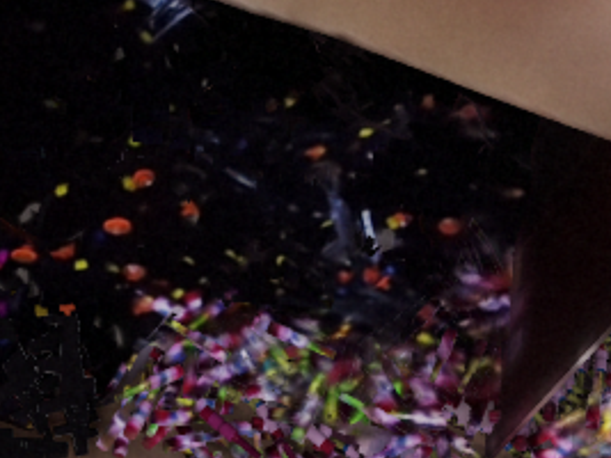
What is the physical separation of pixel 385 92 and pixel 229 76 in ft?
0.561

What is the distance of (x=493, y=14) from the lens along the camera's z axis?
19.03 inches

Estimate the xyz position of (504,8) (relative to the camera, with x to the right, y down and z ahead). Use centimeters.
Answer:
(12.2, -13.5, 48.4)

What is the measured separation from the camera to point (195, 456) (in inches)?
21.32

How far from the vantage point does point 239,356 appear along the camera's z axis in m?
0.579

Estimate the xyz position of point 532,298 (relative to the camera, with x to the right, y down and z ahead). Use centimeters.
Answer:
(19.5, 6.2, 65.7)

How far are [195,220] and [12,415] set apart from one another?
0.674 ft

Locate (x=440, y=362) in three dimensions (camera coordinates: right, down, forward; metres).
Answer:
(0.108, 0.110, 0.608)

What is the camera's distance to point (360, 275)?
26.02 inches

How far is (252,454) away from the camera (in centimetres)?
53.9

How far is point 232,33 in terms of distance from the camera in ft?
2.323

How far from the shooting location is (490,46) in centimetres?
48.2

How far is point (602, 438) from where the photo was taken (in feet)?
2.009

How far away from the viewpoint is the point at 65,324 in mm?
540
